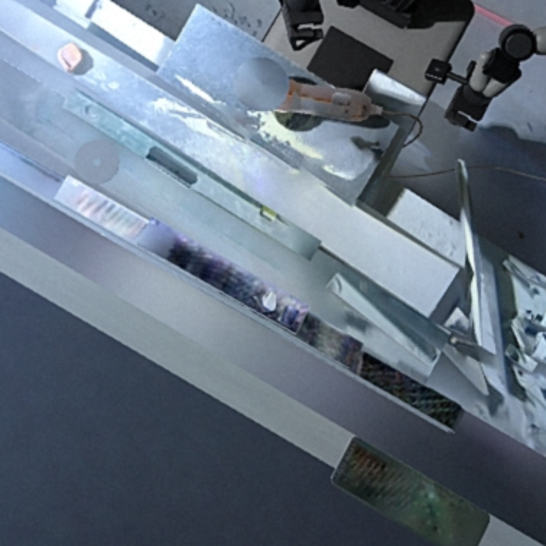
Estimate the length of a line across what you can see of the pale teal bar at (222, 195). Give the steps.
Actual size ≈ 61.8 cm
Edges: (66, 97), (314, 253)
Size in the image = √((314 − 66)² + (253 − 97)²) = 293 px
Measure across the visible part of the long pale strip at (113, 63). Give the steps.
Actual size ≈ 13.1 cm
Edges: (94, 93), (127, 44)
Size in the image = √((127 − 94)² + (93 − 44)²) = 59 px
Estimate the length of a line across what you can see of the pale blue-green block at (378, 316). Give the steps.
Actual size ≈ 26.7 cm
Edges: (331, 279), (434, 360)
Size in the image = √((434 − 331)² + (360 − 279)²) = 131 px
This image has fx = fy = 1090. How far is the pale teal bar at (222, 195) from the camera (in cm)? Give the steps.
Distance = focal length × actual size / size in the image = 1090 × 61.8 / 293 = 229.9 cm
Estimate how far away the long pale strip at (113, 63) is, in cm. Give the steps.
Distance = focal length × actual size / size in the image = 1090 × 13.1 / 59 = 242.0 cm
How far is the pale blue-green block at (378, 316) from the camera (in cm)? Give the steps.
Distance = focal length × actual size / size in the image = 1090 × 26.7 / 131 = 222.2 cm
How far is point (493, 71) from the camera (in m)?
2.08
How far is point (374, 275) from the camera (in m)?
2.30
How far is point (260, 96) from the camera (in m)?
2.27
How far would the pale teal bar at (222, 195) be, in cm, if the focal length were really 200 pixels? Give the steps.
Distance = focal length × actual size / size in the image = 200 × 61.8 / 293 = 42.2 cm
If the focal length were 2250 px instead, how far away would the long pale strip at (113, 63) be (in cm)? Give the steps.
Distance = focal length × actual size / size in the image = 2250 × 13.1 / 59 = 499.6 cm
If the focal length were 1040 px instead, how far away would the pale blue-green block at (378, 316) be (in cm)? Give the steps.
Distance = focal length × actual size / size in the image = 1040 × 26.7 / 131 = 212.0 cm
